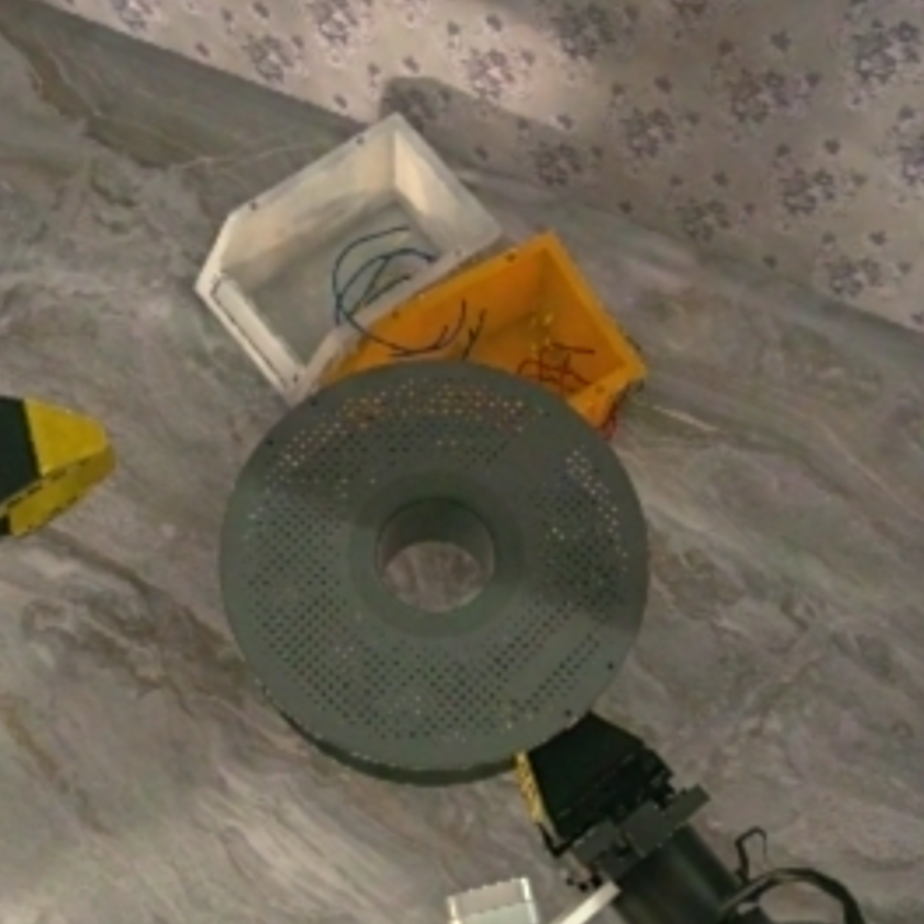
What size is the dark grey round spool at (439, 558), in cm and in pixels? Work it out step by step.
Physical size ≈ 20.1 cm
Endpoints: (282, 717), (582, 416)
Size in the image = √((582 − 282)² + (717 − 416)²) = 425 px
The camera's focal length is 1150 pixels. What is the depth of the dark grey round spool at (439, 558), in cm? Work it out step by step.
Distance from the camera = focal length × physical size ÷ size in the image = 1150 × 20.1 ÷ 425 = 54.4 cm
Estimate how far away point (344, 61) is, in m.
0.83
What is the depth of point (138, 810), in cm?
73.5
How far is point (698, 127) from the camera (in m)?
0.76
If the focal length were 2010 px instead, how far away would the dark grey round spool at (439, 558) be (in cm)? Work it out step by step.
Distance from the camera = focal length × physical size ÷ size in the image = 2010 × 20.1 ÷ 425 = 95.1 cm
